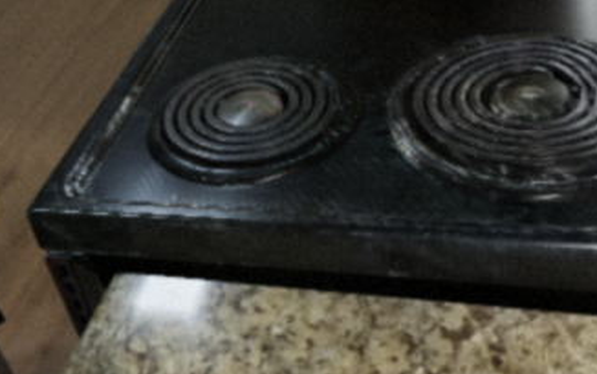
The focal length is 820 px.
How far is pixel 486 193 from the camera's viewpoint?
60.1 cm

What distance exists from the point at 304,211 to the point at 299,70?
17.7 centimetres

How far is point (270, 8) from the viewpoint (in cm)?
86.8

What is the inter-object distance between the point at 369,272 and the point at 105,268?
0.219 meters

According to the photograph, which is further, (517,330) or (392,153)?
(392,153)

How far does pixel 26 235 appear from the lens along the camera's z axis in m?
2.044

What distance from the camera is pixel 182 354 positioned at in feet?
1.928

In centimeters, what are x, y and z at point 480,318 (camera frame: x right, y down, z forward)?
(12.7, 9.1, 58.1)

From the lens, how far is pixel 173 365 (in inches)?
22.88

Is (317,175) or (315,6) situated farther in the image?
(315,6)

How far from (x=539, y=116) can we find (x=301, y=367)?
268mm

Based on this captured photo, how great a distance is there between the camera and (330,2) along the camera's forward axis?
860 millimetres

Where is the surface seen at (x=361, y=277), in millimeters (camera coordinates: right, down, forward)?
(46, 66, 611)

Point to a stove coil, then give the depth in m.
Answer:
(264,120), 0.693 m

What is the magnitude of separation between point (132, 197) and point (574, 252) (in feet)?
1.091

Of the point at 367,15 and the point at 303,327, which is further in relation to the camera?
the point at 367,15

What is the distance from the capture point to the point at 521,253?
0.558 metres

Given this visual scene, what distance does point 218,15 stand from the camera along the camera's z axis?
87.1 cm
